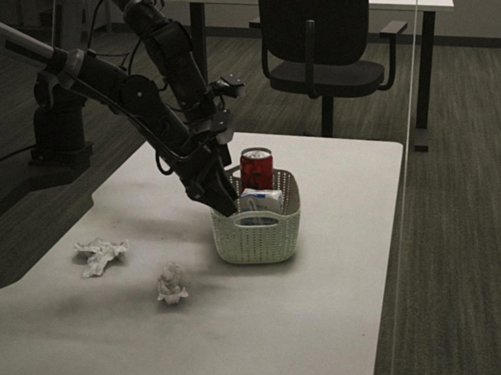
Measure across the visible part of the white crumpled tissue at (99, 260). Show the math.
True size: about 8.2 cm
Endpoints: (84, 270), (128, 242)
Size in pixels = sqrt((128 - 84)^2 + (270 - 242)^2) = 52 px
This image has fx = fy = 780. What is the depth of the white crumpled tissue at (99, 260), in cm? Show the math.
Distance from the camera = focal length * true size / size in pixels = 780 * 8.2 / 52 = 123.0 cm
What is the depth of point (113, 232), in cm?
138.4
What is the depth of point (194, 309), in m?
1.16
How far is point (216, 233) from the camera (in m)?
1.26
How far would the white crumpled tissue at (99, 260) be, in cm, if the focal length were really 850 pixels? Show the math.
Distance from the camera = focal length * true size / size in pixels = 850 * 8.2 / 52 = 134.0 cm
